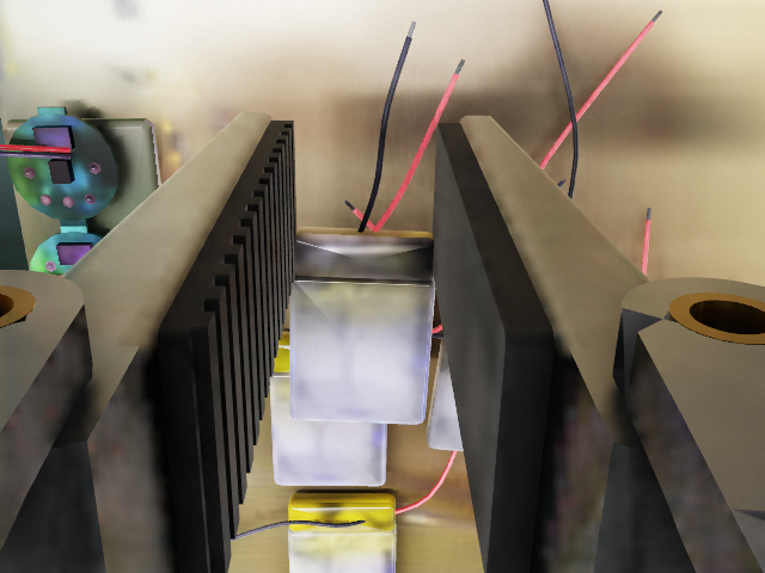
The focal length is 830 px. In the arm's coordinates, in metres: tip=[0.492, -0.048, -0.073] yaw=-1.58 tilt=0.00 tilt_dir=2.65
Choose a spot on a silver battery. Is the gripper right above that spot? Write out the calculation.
Silver battery: at (347, 529)
Going straight down, the gripper lands at: (366, 159)
Error right in the picture ~ -0.003 m
Error up in the picture ~ -0.068 m
Picture right, in the arm's axes = (cos(yaw), sin(yaw)) = (cos(-1.58), sin(-1.58)) = (-0.009, -1.000)
Picture up, in the arm's axes = (-sin(yaw), cos(yaw)) = (1.000, -0.009)
Move = error right * picture right + error up * picture up = -0.003 * (-0.009, -1.000) + (-0.068) * (1.000, -0.009) = (-0.068, 0.004) m
Goal = tip + move = (0.492, -0.048) + (-0.068, 0.004) = (0.424, -0.044) m
Length of the move = sqrt((-0.068)**2 + 0.004**2) = 0.068 m
Lined up (within 0.02 m)? 0.068 >= 0.02, so no
